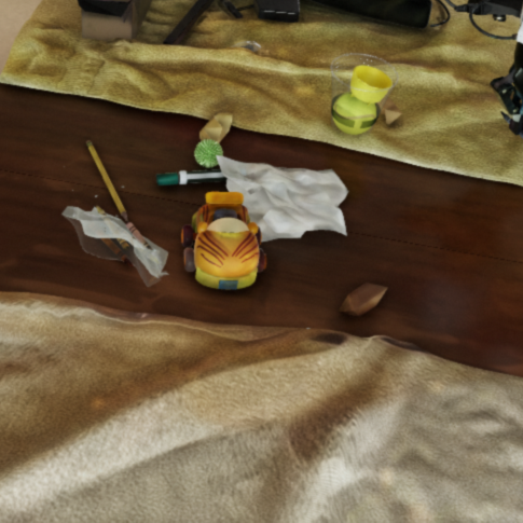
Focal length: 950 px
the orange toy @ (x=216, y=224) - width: 100 mm.
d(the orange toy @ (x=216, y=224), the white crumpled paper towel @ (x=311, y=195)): 197 mm.
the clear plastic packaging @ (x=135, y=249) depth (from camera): 1102 mm.
